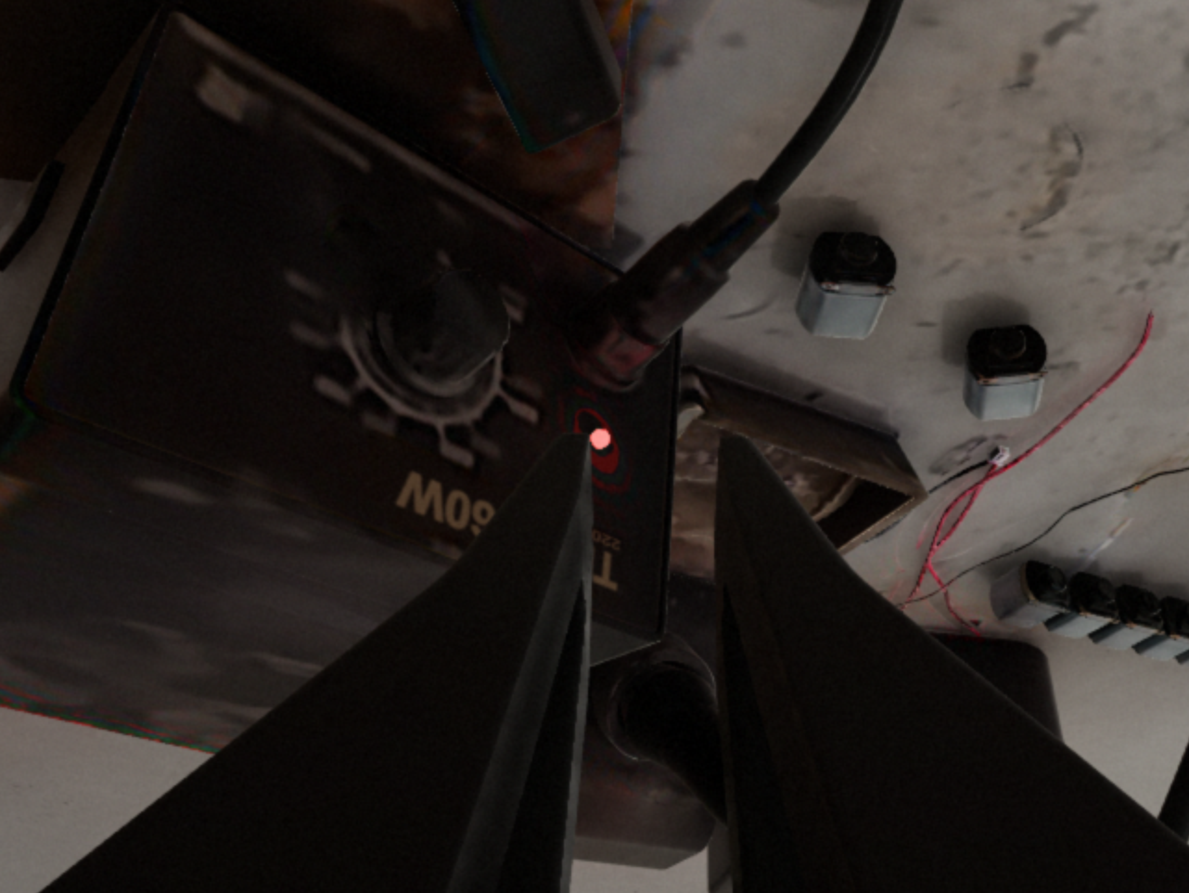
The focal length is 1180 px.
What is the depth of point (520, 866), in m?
0.099
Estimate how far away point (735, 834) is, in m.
0.104
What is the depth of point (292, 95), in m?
0.203
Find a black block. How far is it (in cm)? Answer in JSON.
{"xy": [536, 34], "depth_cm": 19.5}
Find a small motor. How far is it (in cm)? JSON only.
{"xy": [998, 374], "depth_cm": 27.8}
